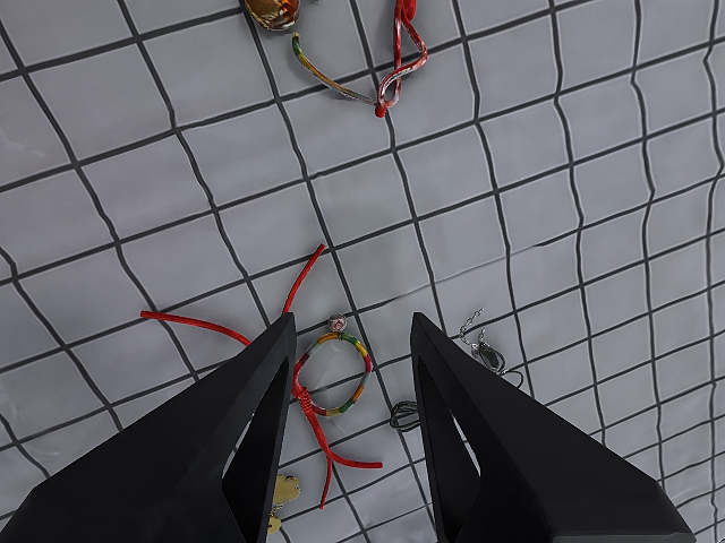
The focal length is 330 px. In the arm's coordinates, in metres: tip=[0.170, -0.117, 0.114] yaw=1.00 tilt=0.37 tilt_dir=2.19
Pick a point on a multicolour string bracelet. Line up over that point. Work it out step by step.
Multicolour string bracelet: pixel (335, 326)
Where the gripper would land: (337, 279)
Gap right in the picture: about -0.001 m
Gap up in the picture: about -0.024 m
Picture right, in the arm's axes = (cos(yaw), sin(yaw)) = (cos(1.00), sin(1.00)) = (0.540, 0.841)
Picture up, in the arm's axes = (-sin(yaw), cos(yaw)) = (-0.841, 0.540)
Move = gap right * picture right + gap up * picture up = -0.001 * (0.540, 0.841) + (-0.024) * (-0.841, 0.540) = (0.020, -0.014) m
New position = tip + move = (0.170, -0.117) + (0.020, -0.014) = (0.190, -0.131) m
Length of the move = sqrt(0.020^2 + (-0.014)^2) = 0.024 m
Lined up already (within 0.02 m)? 0.024 >= 0.02, so no
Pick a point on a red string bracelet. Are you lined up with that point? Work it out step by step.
Red string bracelet: pixel (343, 460)
Where the gripper would land: (337, 279)
Gap right in the picture: about 0.003 m
Gap up in the picture: about -0.114 m
Picture right, in the arm's axes = (cos(yaw), sin(yaw)) = (cos(1.00), sin(1.00)) = (0.540, 0.841)
Picture up, in the arm's axes = (-sin(yaw), cos(yaw)) = (-0.841, 0.540)
Move = gap right * picture right + gap up * picture up = 0.003 * (0.540, 0.841) + (-0.114) * (-0.841, 0.540) = (0.097, -0.059) m
New position = tip + move = (0.170, -0.117) + (0.097, -0.059) = (0.267, -0.176) m
Length of the move = sqrt(0.097^2 + (-0.059)^2) = 0.114 m
Lined up (within 0.02 m)? 0.114 >= 0.02, so no
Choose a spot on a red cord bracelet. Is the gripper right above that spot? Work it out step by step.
Red cord bracelet: pixel (402, 10)
Where the gripper would land: (337, 279)
Gap right in the picture: about 0.027 m
Gap up in the picture: about 0.123 m
Picture right, in the arm's axes = (cos(yaw), sin(yaw)) = (cos(1.00), sin(1.00)) = (0.540, 0.841)
Picture up, in the arm's axes = (-sin(yaw), cos(yaw)) = (-0.841, 0.540)
Move = gap right * picture right + gap up * picture up = 0.027 * (0.540, 0.841) + 0.123 * (-0.841, 0.540) = (-0.089, 0.089) m
New position = tip + move = (0.170, -0.117) + (-0.089, 0.089) = (0.081, -0.028) m
Length of the move = sqrt((-0.089)^2 + 0.089^2) = 0.126 m
Lined up (within 0.02 m)? 0.126 >= 0.02, so no
